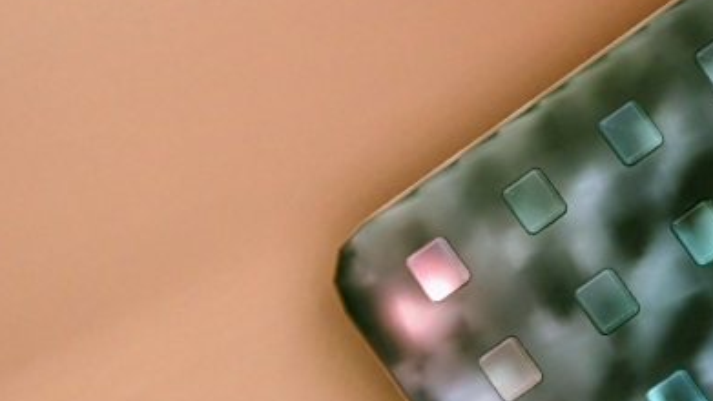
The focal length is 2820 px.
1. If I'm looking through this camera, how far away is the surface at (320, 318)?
32.0 cm
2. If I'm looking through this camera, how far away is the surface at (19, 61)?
32.5 cm
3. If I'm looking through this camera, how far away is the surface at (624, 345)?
29.7 cm
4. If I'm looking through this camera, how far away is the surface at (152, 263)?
32.2 cm
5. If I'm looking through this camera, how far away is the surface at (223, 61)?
32.4 cm
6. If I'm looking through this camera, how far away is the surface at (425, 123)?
32.1 cm
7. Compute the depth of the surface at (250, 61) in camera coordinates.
32.3 cm
